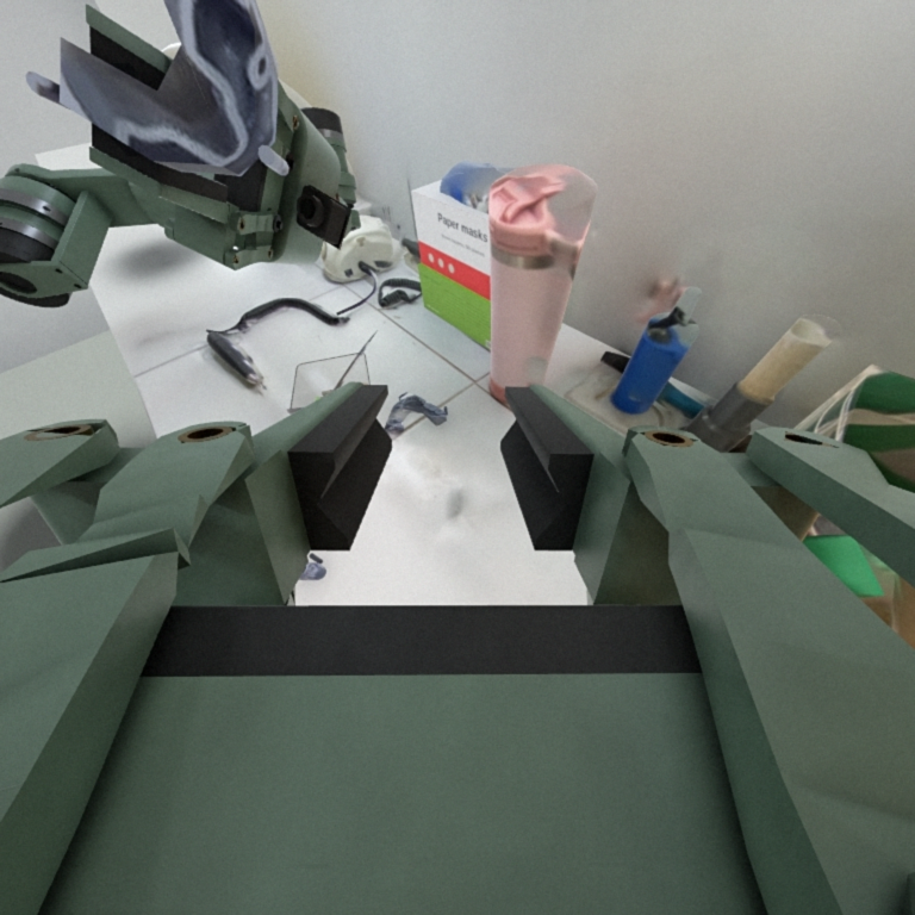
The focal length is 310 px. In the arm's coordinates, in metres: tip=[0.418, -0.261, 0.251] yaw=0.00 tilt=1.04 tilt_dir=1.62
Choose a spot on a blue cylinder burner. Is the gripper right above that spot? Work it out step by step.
Blue cylinder burner: pixel (674, 331)
Going straight down, the gripper lands at: (468, 583)
Offset right in the image ≈ 0.220 m
Offset up in the image ≈ 0.218 m
Image right, in the arm's axes = (cos(yaw), sin(yaw)) = (cos(0.00), sin(0.00)) = (1.000, 0.000)
Image up, in the arm's axes = (-sin(yaw), cos(yaw)) = (0.000, 1.000)
Move = offset right * image right + offset up * image up = 0.220 * (1.000, 0.000) + 0.218 * (0.000, 1.000) = (0.220, 0.218) m
Goal = tip + move = (0.418, -0.261) + (0.220, 0.218) = (0.638, -0.043) m
Length of the move = sqrt(0.220^2 + 0.218^2) = 0.310 m
Lined up (within 0.02 m)? 0.310 >= 0.02, so no
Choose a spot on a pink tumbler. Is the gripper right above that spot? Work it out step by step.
Pink tumbler: pixel (520, 274)
Going straight down, the gripper lands at: (468, 583)
Offset right in the image ≈ 0.058 m
Offset up in the image ≈ 0.237 m
Image right, in the arm's axes = (cos(yaw), sin(yaw)) = (cos(0.00), sin(0.00)) = (1.000, 0.000)
Image up, in the arm's axes = (-sin(yaw), cos(yaw)) = (0.000, 1.000)
Move = offset right * image right + offset up * image up = 0.058 * (1.000, 0.000) + 0.237 * (0.000, 1.000) = (0.058, 0.237) m
Goal = tip + move = (0.418, -0.261) + (0.058, 0.237) = (0.476, -0.024) m
Length of the move = sqrt(0.058^2 + 0.237^2) = 0.244 m
Lined up (within 0.02 m)? 0.244 >= 0.02, so no
